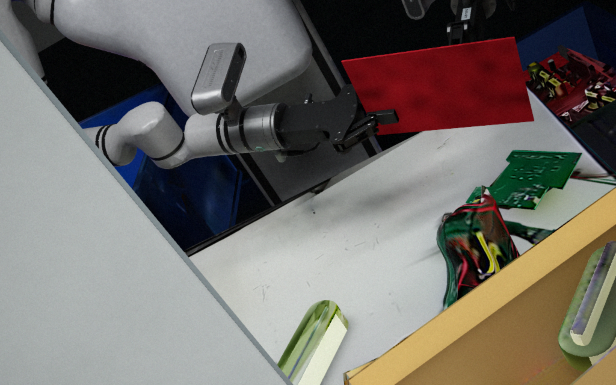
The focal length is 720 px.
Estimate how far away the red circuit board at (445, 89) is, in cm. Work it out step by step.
Real size: about 17.9 cm
Edge pixels: (361, 102), (524, 77)
Apparent size = sqrt((524 - 361)^2 + (102 - 77)^2) = 165 px
Distance = focal length * real size / apparent size = 720 * 17.9 / 165 = 78.1 cm
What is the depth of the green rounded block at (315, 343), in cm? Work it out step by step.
Real size: about 5.2 cm
Edge pixels: (294, 332), (334, 354)
Apparent size = sqrt((334 - 294)^2 + (354 - 332)^2) = 46 px
Distance = focal length * real size / apparent size = 720 * 5.2 / 46 = 81.4 cm
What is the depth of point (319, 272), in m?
0.957
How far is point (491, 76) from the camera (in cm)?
74.2
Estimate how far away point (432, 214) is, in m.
0.935
